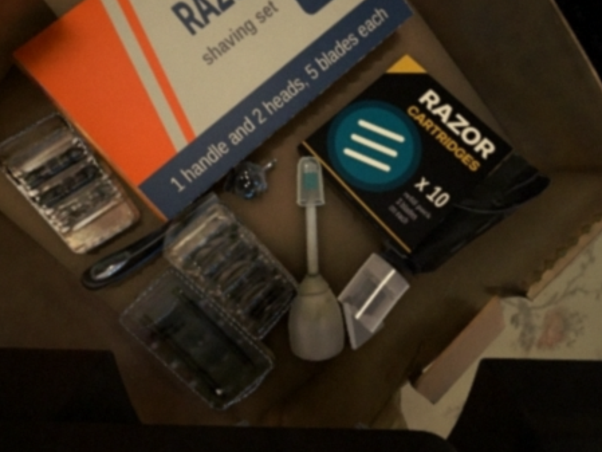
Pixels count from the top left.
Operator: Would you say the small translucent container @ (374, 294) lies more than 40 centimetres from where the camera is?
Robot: No
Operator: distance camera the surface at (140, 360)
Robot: Approximately 0.226 metres.
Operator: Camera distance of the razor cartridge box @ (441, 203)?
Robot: Close to 0.227 metres.
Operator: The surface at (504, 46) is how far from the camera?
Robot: 0.211 metres from the camera.
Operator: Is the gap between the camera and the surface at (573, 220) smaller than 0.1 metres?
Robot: No
